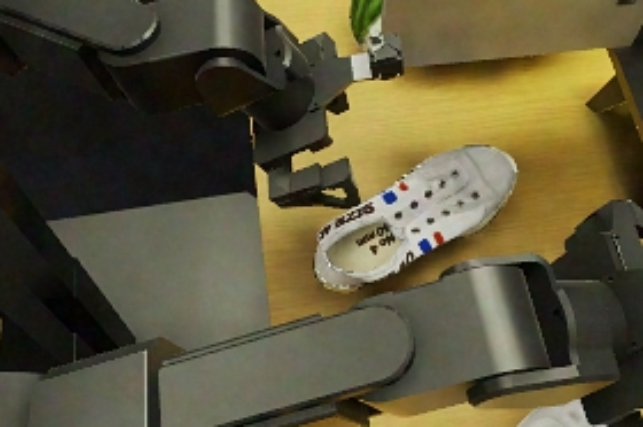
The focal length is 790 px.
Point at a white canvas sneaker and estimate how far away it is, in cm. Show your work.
Pixel: (416, 210)
Endpoints: (312, 264), (516, 165)
Size in pixels = √((516 − 312)² + (264 − 165)²) = 227 px
Actual size ≈ 24.2 cm
Depth = focal length × actual size / size in pixels = 790 × 24.2 / 227 = 84.2 cm
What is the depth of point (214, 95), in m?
0.560
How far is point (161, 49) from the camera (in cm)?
54.1
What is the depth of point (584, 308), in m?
0.440
